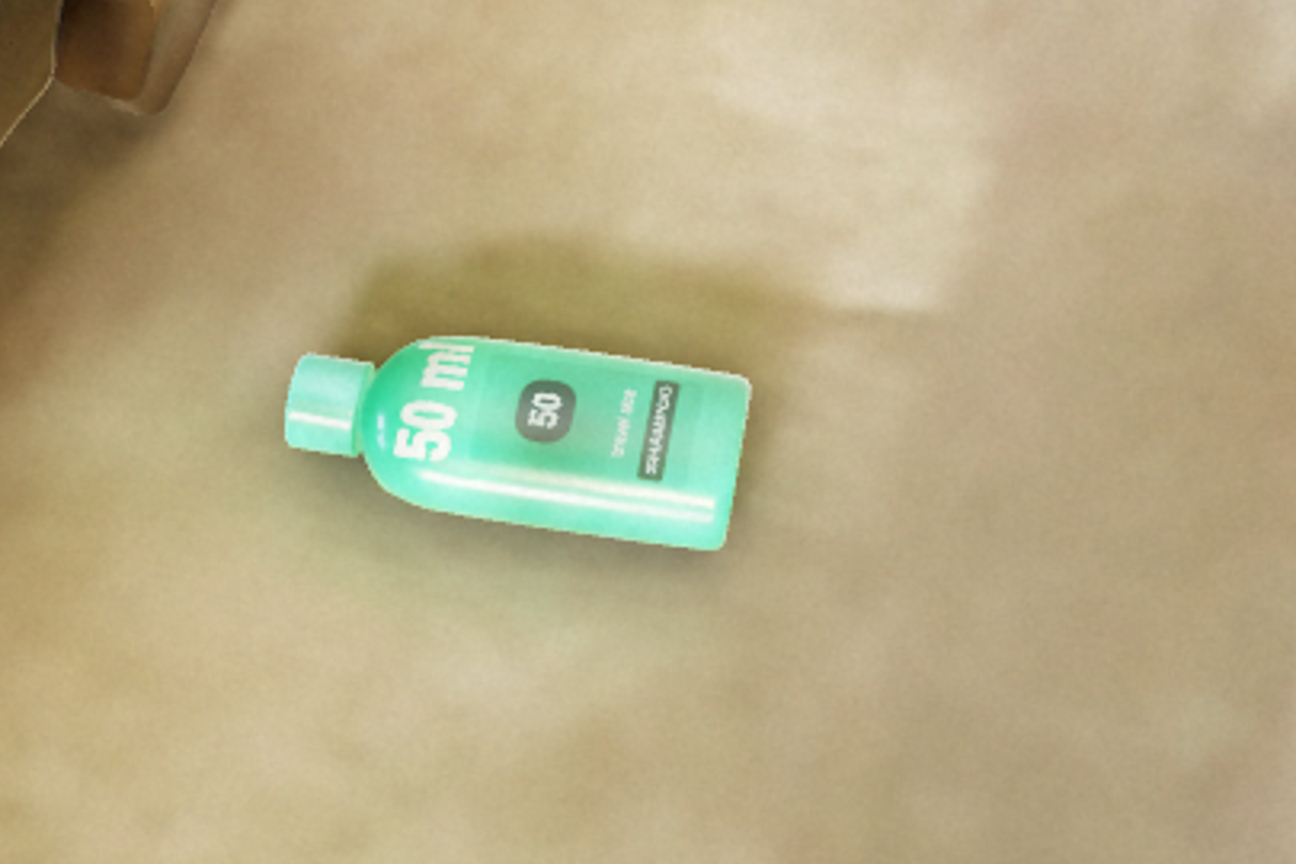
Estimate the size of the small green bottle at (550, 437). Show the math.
True size ≈ 9.7 cm
Endpoints: (288, 397), (738, 466)
Size in the image = √((738 - 288)² + (466 - 397)²) = 455 px
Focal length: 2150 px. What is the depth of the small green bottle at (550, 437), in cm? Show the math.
Distance = focal length · true size / size in the image = 2150 · 9.7 / 455 = 45.8 cm
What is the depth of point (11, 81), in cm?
43.3
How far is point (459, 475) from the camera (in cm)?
45.3
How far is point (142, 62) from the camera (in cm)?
48.1
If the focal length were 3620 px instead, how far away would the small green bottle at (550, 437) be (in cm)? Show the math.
Distance = focal length · true size / size in the image = 3620 · 9.7 / 455 = 77.2 cm
